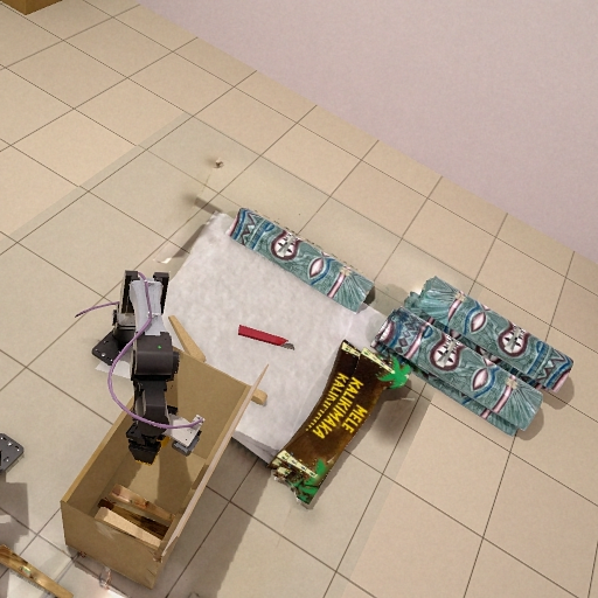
(1) Any idea how far the red utility knife @ (257, 335) is from the teal tiki face panel @ (457, 366) in meters?
Solution: 0.6
(2) How far does the teal tiki face panel @ (457, 366) lie from the point of view of this shot in meters?
Solution: 2.0
(3) Now determine: point (103, 480) or the dark brown lettered sign @ (341, 422), which is farther from the camera?
Solution: dark brown lettered sign @ (341, 422)
(4) Give the 3D distance separating the dark brown lettered sign @ (341, 422) and point (388, 326). Report lengths in meters.
Solution: 0.4
